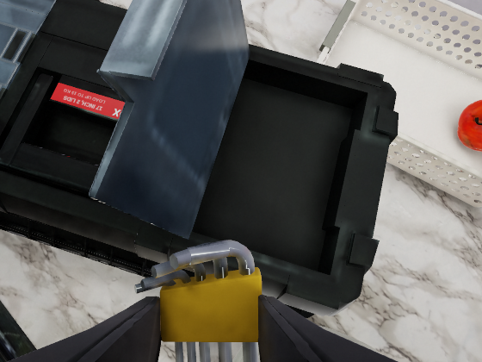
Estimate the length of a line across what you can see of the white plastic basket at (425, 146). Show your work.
Real size ≈ 21.9 cm
Opposite edges: (411, 173), (481, 15)
Size in the image = sqrt((481 - 411)^2 + (173 - 15)^2) = 173 px
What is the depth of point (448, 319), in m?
0.38
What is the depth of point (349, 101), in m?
0.24
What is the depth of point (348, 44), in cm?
47.6
